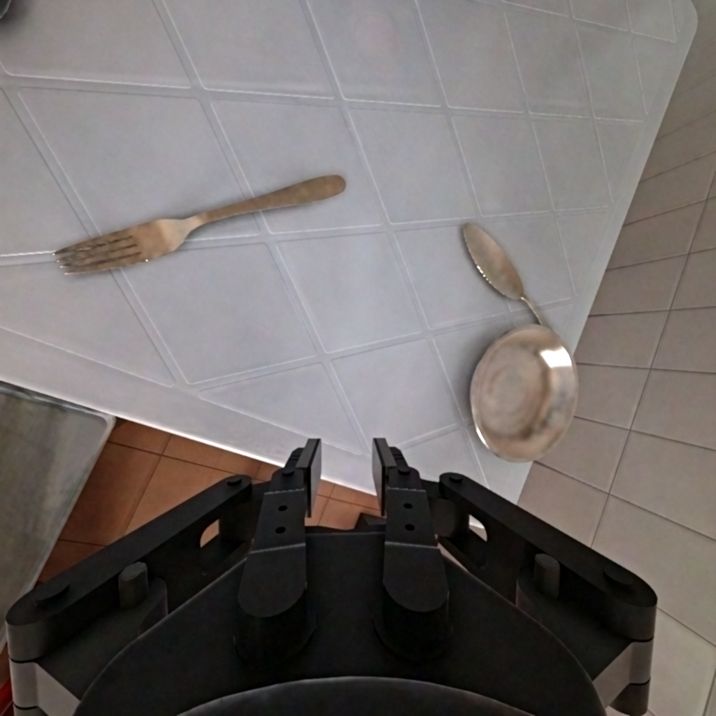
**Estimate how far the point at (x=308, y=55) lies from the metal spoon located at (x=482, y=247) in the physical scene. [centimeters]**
roughly 23.3 centimeters

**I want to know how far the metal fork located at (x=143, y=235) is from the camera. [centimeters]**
roughly 20.1 centimeters

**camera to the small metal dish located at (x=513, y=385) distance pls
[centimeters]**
roughly 32.7 centimeters

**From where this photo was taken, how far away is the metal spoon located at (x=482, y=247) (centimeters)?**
roughly 30.0 centimeters

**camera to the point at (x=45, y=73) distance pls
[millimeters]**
roughly 180 millimeters

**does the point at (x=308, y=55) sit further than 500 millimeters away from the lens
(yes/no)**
no

